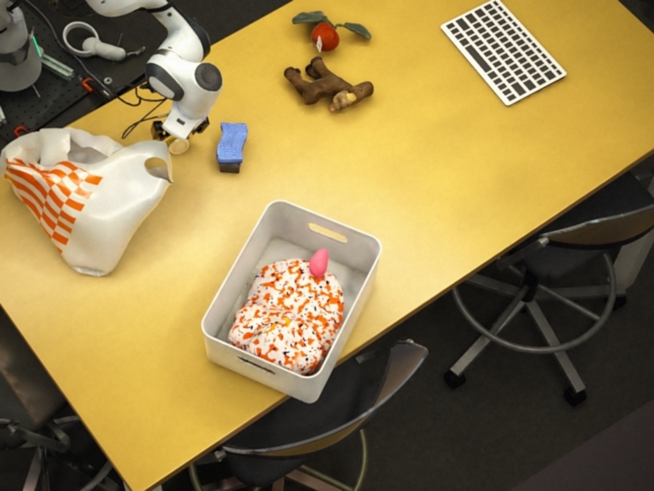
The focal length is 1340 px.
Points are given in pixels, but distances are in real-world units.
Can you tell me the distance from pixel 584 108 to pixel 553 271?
1.417 ft

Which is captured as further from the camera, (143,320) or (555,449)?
(555,449)

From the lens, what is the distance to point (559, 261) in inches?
139.42

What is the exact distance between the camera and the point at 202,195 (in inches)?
130.10

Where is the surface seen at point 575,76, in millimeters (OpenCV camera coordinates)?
(652, -444, 3526)

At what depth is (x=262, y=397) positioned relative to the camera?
3.042m

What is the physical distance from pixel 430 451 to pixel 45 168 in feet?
5.049

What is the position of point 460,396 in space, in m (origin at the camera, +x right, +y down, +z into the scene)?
(0.412, 0.465, 4.152)

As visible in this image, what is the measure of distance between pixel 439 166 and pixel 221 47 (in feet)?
2.186

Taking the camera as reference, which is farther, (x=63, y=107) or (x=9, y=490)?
(x=9, y=490)

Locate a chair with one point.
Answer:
[561,243]

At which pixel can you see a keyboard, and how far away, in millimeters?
(520, 72), 3510 millimeters

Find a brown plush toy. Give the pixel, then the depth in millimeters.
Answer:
[340, 91], 3417 millimeters

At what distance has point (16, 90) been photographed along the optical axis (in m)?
3.472

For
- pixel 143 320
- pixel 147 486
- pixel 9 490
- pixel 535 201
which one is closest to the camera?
pixel 147 486

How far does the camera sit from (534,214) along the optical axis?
3.310 m

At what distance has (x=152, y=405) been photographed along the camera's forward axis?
9.918ft

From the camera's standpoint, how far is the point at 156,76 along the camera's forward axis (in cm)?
305.9

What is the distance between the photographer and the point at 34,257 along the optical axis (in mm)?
3201

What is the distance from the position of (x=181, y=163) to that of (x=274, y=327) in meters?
0.615
